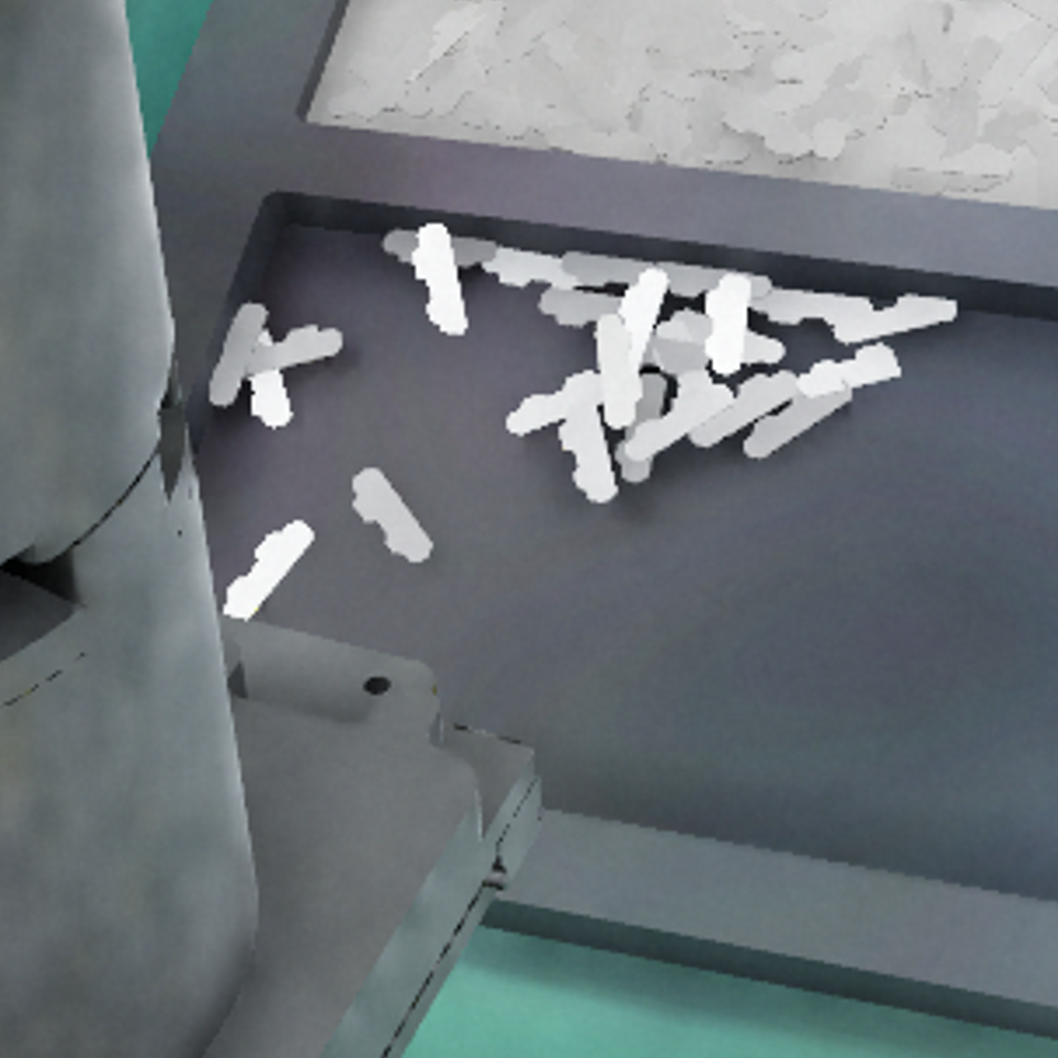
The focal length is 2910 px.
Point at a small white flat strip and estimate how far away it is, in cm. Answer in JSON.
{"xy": [445, 277], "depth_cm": 40.4}
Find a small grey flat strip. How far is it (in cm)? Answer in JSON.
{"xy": [403, 522], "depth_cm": 38.7}
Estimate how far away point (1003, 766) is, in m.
0.355
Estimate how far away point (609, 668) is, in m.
0.371
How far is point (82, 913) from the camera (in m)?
0.207
